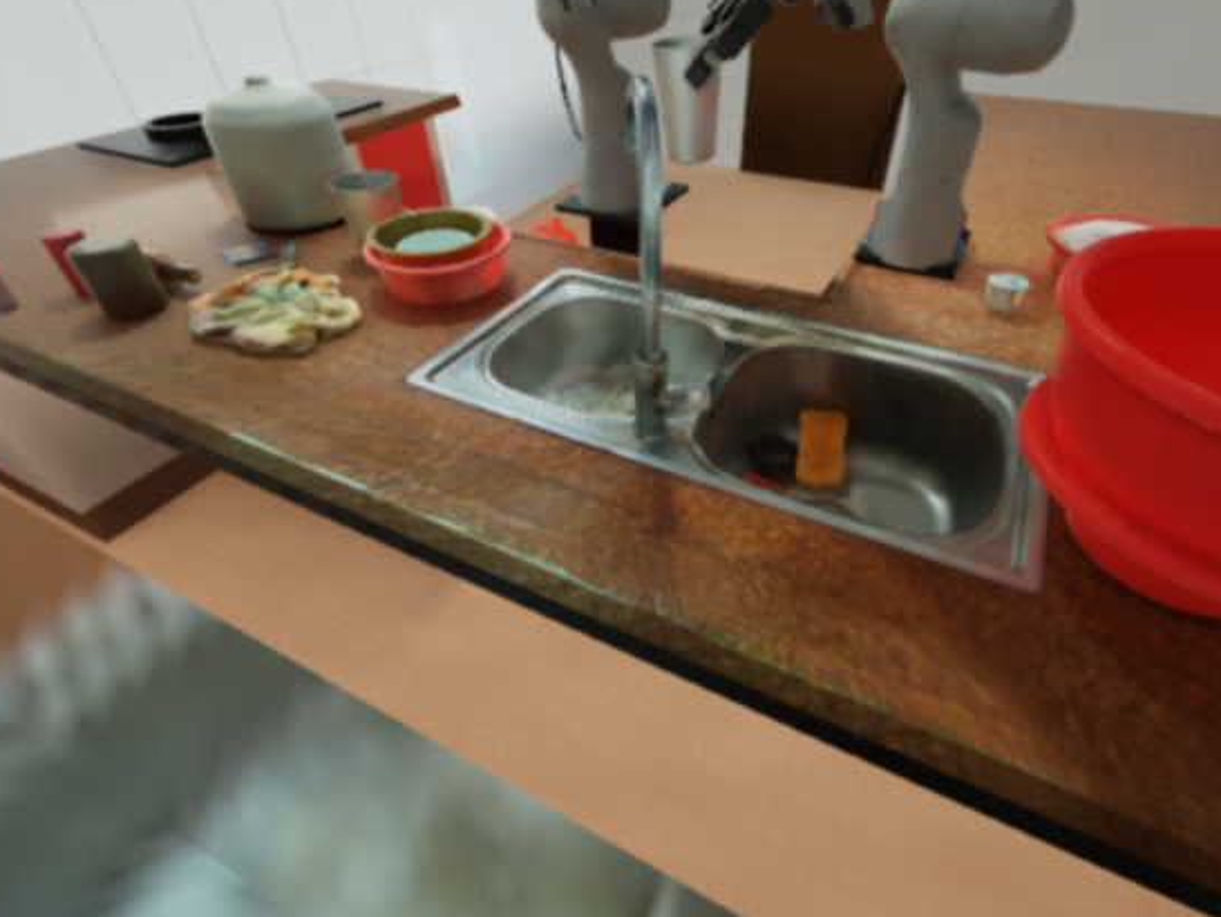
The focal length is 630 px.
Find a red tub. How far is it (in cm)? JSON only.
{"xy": [1083, 508], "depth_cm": 52.4}
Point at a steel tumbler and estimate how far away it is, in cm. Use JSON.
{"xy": [698, 142], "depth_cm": 74.0}
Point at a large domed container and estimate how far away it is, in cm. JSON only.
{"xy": [253, 139], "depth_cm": 111.8}
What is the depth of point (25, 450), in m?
1.424
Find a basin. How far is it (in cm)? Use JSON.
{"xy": [399, 227], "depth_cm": 106.9}
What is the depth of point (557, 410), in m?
0.830
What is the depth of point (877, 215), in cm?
110.3
